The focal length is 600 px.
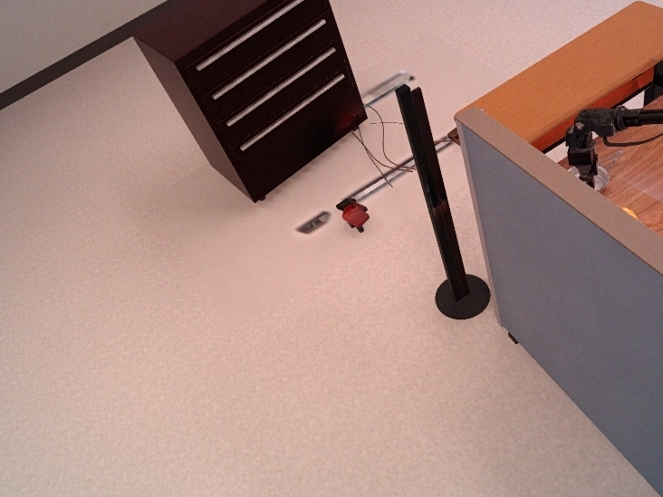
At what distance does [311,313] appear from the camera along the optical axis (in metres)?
2.253

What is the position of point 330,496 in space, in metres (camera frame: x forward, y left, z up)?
(1.776, 0.004, -0.738)

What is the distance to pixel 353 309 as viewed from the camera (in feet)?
7.232

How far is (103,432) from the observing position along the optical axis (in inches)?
86.33

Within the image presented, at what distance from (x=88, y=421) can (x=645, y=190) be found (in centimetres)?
201.1

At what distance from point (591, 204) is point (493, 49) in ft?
6.945

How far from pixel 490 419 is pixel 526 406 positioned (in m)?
0.112

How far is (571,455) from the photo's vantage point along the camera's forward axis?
1643 mm

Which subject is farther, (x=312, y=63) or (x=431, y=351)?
(x=312, y=63)

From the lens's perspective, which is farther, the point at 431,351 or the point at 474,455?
the point at 431,351

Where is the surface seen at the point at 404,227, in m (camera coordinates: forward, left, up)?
(2.391, -0.290, 0.083)

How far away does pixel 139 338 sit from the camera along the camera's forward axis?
8.034 ft

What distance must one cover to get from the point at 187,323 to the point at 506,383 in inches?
49.94

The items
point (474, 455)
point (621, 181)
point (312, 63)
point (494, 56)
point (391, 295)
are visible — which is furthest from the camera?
point (494, 56)

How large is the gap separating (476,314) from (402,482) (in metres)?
0.605

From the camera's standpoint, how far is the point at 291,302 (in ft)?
7.607

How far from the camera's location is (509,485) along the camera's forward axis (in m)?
1.642

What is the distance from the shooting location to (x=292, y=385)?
2.072 meters

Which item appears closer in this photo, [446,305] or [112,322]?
[446,305]

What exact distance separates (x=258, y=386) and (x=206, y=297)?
53.2 centimetres

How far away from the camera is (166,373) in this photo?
2.283m

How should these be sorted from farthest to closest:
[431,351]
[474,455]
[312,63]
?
[312,63]
[431,351]
[474,455]

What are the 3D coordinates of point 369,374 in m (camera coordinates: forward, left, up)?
(2.005, -0.129, -0.422)
